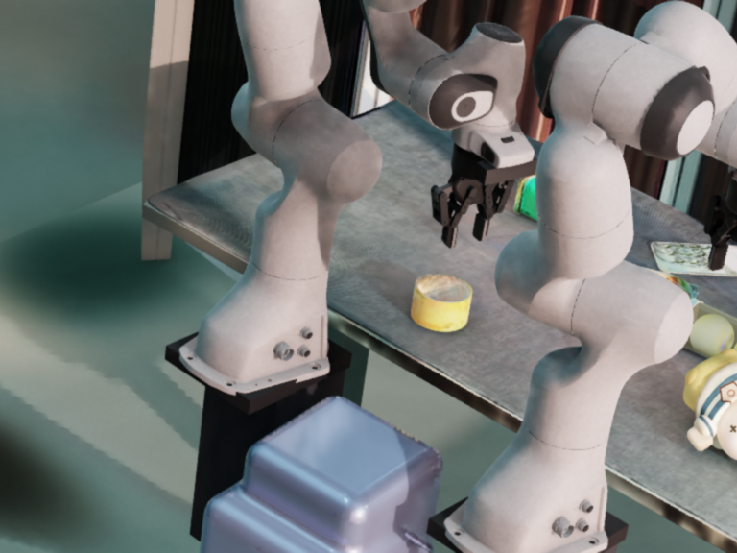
- which one is more distant the yellow tape roll @ x=447, y=306 or the surface at x=544, y=267
- The yellow tape roll @ x=447, y=306, by depth.
- If I drew a straight line from the surface at x=544, y=267 to the yellow tape roll @ x=447, y=306, how long would it be? Round it.
- 63 cm
- distance from camera to the surface at x=238, y=52? Round it.
- Roughly 447 cm from the viewpoint.
- What's the depth of the surface at x=311, y=468 in this frame? Round it.
- 293 cm from the camera.
- Relative to the surface at x=688, y=23, how far back does the surface at x=377, y=20 sit? Round it.
- The surface at x=377, y=20 sits 55 cm further back.
